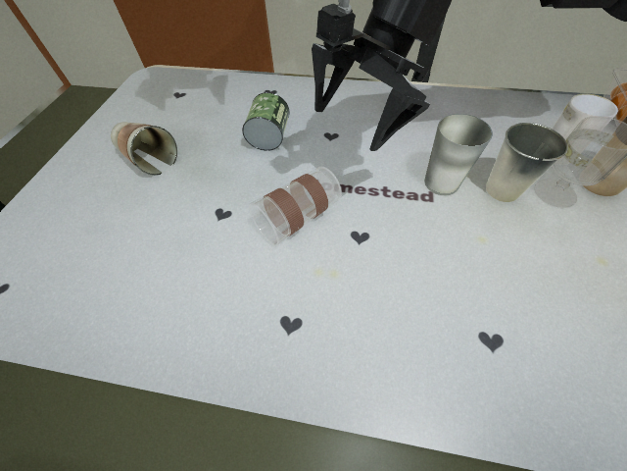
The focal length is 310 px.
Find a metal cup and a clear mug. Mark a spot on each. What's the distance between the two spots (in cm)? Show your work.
Metal cup: pixel (532, 148), depth ≈ 47.8 cm
Clear mug: pixel (297, 200), depth ≈ 44.2 cm
Difference across the image ≈ 36.9 cm
Depth difference = 47.8 - 44.2 = 3.6 cm
Total distance = √(difference across the image² + depth difference²) = √(36.9² + 3.6²) = 37.1 cm
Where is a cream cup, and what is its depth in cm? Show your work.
Location: (161, 140)
Opposite edges: (129, 160), (161, 127)
Span in pixels = √((161 - 129)² + (160 - 127)²) = 46 px
True span ≈ 7.8 cm
Depth = focal length × true span / span in pixels = 310 × 7.8 / 46 = 52.6 cm
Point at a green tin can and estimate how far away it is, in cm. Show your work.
Location: (268, 129)
Opposite edges: (257, 149), (275, 94)
Span in pixels = √((275 - 257)² + (149 - 94)²) = 58 px
True span ≈ 10.4 cm
Depth = focal length × true span / span in pixels = 310 × 10.4 / 58 = 55.6 cm
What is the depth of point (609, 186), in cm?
48.8
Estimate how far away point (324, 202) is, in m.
0.465
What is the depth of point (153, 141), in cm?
59.5
